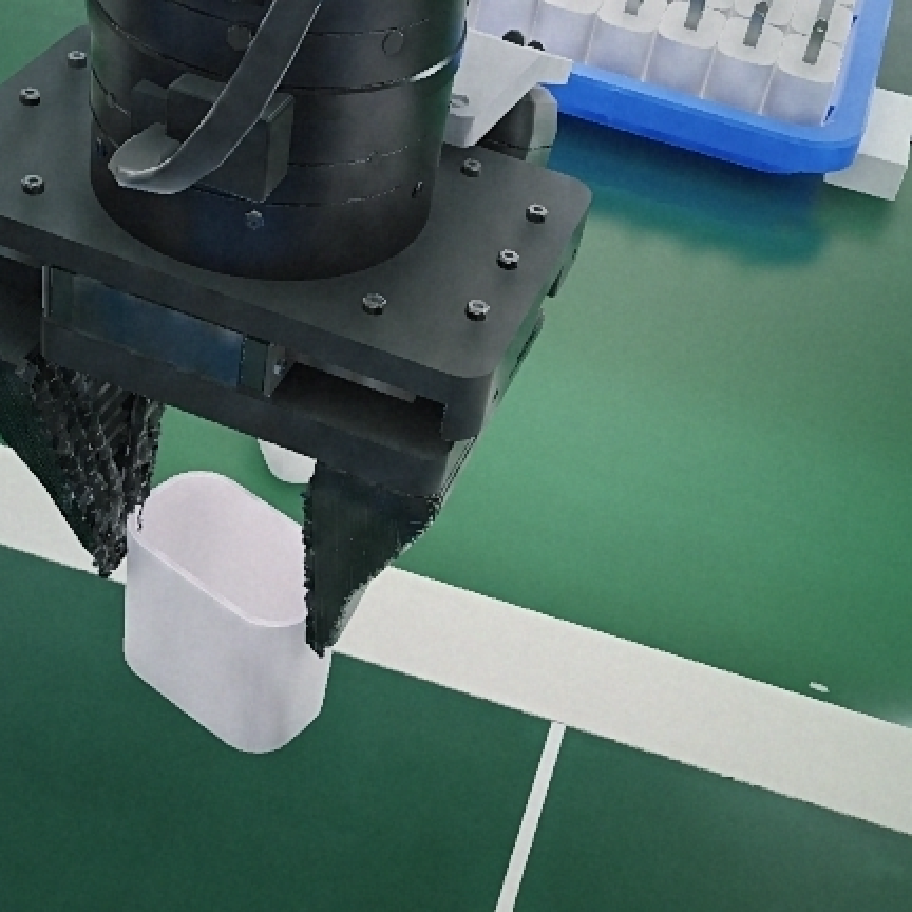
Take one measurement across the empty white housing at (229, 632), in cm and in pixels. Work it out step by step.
Actual size ≈ 5.7 cm
Edges: (229, 479), (229, 745)
Size in pixels = 745 − 479 = 266 px
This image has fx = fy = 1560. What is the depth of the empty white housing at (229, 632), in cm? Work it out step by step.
Depth = focal length × actual size ÷ size in pixels = 1560 × 5.7 ÷ 266 = 33.4 cm
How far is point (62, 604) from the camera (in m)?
0.450
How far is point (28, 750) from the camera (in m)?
0.410
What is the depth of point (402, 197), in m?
0.245
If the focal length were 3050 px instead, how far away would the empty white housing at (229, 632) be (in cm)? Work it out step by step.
Depth = focal length × actual size ÷ size in pixels = 3050 × 5.7 ÷ 266 = 65.4 cm
